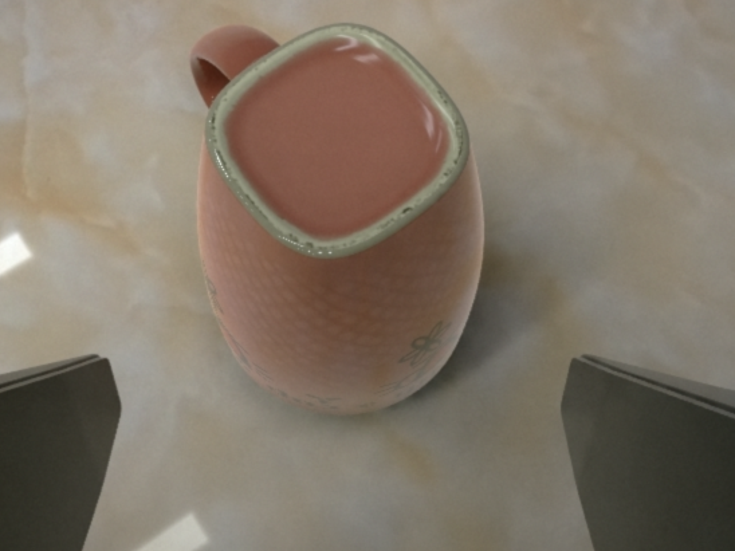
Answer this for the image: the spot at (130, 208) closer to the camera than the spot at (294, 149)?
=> No
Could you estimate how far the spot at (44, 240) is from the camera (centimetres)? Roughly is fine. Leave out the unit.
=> 25
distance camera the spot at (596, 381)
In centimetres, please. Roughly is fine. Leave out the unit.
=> 11
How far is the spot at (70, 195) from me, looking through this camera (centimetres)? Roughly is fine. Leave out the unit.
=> 26
